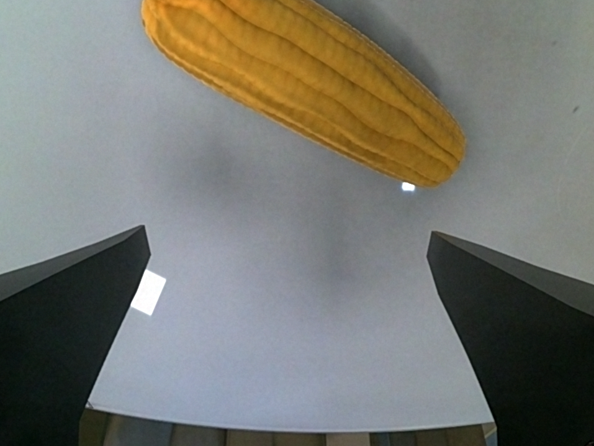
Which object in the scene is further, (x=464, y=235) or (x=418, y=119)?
(x=464, y=235)

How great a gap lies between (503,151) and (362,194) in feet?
0.308

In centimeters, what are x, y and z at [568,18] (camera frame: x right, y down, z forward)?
(14.8, -10.9, 16.9)

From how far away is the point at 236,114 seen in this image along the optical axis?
0.697 feet

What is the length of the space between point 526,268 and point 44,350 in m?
0.102

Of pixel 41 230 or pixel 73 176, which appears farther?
pixel 41 230

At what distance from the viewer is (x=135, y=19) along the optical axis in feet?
0.571

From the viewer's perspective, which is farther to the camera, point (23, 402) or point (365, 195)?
point (365, 195)

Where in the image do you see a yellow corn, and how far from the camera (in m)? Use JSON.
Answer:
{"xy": [277, 41], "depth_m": 0.137}

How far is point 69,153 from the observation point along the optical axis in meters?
0.225

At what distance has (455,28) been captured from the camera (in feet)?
0.588

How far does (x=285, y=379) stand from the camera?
1.359ft

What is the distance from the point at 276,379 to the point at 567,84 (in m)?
0.376

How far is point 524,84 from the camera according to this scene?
198 millimetres

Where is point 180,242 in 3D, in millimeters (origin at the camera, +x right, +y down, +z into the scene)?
(-81, 14, 276)

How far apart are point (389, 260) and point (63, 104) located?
0.785 ft

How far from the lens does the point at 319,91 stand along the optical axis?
5.94 inches

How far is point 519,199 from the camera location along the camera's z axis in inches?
10.00
